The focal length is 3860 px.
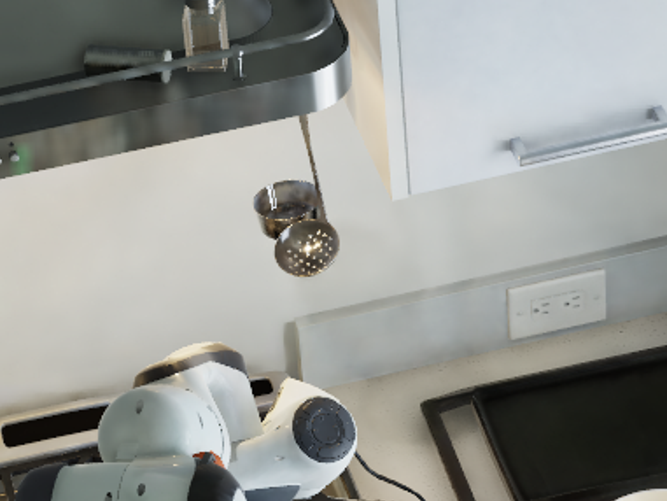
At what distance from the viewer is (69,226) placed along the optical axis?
447.4cm

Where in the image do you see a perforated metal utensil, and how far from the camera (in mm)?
(307, 267), 4267 mm

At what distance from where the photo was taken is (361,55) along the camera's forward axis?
4138 millimetres

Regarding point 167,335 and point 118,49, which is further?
point 167,335

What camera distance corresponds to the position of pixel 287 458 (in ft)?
12.68

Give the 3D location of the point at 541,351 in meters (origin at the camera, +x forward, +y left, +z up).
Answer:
(4.723, -0.254, -0.123)

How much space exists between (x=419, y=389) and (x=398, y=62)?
29.03 inches

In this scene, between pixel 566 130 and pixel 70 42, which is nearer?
pixel 70 42

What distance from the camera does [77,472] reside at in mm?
3517

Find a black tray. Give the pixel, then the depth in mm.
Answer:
(550, 465), 4527 mm

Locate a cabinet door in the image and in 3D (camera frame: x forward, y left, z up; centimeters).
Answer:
[573, 20], at (407.4, -25.3, 24.3)

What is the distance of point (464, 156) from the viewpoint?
414.4 cm

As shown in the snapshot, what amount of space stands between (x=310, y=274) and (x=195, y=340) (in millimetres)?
426

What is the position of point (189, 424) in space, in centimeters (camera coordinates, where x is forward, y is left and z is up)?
(357.3, 13.3, -16.1)

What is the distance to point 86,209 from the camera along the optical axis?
4466 millimetres

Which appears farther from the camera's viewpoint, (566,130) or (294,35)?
(566,130)

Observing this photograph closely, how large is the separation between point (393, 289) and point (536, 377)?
0.664ft

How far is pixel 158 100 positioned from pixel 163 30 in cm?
9.3

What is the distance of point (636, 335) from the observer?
4735mm

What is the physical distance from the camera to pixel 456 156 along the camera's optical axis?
4141mm
